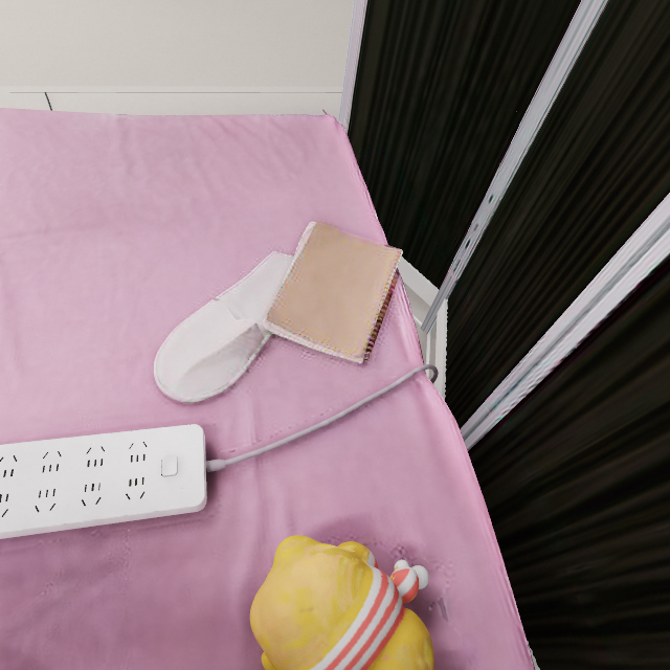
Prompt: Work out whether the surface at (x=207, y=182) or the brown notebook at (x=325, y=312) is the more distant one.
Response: the surface at (x=207, y=182)

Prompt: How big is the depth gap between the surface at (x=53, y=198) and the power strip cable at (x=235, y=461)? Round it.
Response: 21 cm

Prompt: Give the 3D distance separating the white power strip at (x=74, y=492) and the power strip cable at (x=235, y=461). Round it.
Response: 16 cm

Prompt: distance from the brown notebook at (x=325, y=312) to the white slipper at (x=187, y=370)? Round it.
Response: 20 cm

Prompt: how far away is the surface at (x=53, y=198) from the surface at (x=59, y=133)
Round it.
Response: 16 cm

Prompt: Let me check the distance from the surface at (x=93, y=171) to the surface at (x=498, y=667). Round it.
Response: 87 cm

